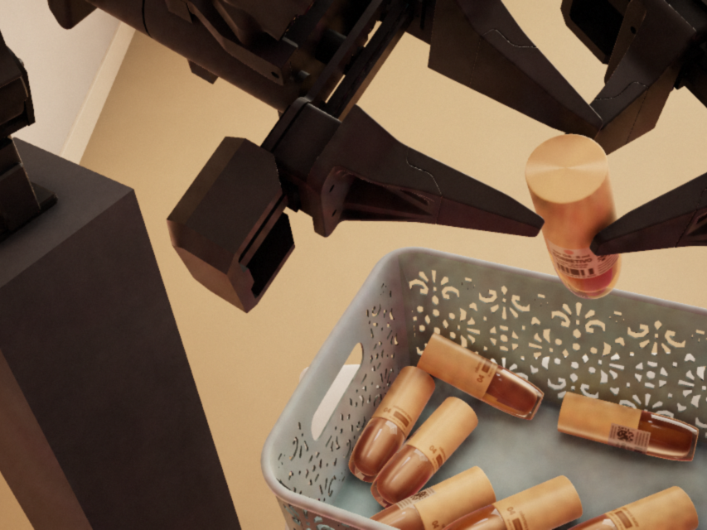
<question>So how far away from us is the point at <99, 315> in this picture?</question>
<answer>692 mm</answer>
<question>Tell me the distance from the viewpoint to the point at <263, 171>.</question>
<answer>284 mm</answer>
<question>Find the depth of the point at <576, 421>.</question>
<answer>613 mm</answer>
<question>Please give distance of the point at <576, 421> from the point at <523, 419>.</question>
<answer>43 mm</answer>
